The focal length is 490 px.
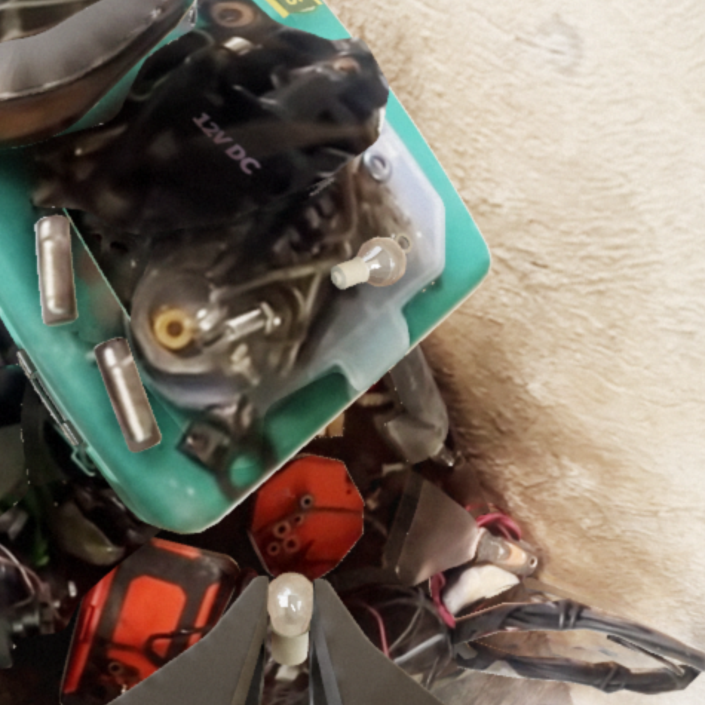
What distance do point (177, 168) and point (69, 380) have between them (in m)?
0.076

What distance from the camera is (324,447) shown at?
1.330ft

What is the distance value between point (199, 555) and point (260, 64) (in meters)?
0.284

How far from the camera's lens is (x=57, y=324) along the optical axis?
13.3 centimetres

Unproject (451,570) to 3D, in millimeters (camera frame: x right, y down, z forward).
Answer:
(97, 205, 425)

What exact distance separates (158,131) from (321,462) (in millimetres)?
288

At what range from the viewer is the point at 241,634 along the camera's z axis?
0.069m

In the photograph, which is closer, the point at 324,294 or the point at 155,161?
the point at 155,161

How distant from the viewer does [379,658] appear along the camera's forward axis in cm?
6.5

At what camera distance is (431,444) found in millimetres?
434

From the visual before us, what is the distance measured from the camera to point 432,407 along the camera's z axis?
0.428 meters

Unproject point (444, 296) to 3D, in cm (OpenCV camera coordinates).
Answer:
(4.2, -2.6, 22.0)

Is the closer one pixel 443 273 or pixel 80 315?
pixel 80 315

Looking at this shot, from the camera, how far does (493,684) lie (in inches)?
19.34

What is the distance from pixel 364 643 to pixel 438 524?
0.342 metres

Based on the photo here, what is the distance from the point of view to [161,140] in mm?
142

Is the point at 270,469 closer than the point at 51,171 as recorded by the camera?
No
